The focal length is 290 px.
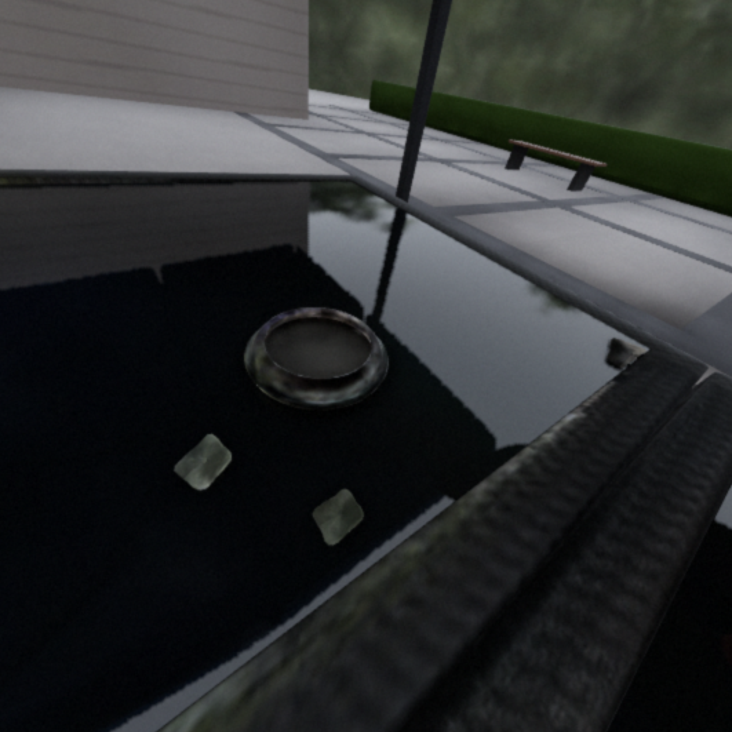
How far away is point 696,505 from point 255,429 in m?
0.31

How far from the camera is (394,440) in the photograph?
0.21m

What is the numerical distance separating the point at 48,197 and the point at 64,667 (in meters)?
0.58

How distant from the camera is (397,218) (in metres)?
0.58

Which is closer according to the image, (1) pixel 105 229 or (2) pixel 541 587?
(2) pixel 541 587

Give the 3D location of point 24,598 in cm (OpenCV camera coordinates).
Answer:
(-15.0, 10.2, 11.8)

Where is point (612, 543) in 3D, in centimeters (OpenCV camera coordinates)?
(14.8, 10.8, 17.2)

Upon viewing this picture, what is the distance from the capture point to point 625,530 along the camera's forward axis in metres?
0.18

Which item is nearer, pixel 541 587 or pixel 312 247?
pixel 541 587

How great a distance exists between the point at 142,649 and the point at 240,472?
83 millimetres

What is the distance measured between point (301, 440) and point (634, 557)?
0.701 ft

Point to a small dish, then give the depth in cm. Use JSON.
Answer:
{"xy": [316, 357], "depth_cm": 25.1}

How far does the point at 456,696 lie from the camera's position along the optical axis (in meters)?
0.11

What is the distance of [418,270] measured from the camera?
1.390 feet

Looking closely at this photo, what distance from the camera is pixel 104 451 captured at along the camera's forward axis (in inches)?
6.72

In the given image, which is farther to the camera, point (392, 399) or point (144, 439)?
point (392, 399)

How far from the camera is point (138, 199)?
466mm

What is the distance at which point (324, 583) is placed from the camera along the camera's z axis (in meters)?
0.14
